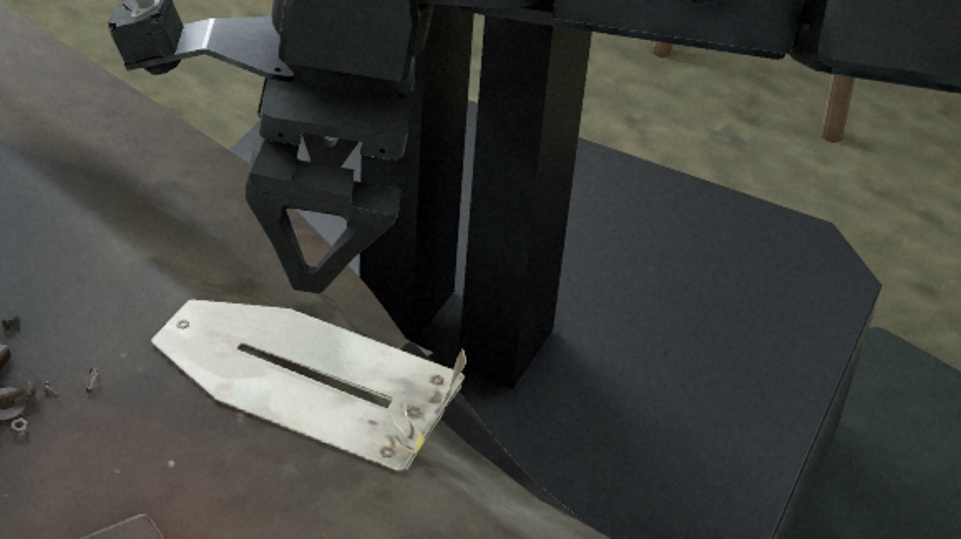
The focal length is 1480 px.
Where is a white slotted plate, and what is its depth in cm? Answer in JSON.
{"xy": [420, 392], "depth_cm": 80.3}
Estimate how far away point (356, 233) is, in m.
0.663
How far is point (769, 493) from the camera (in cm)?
112.3
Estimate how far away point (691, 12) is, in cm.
61.0
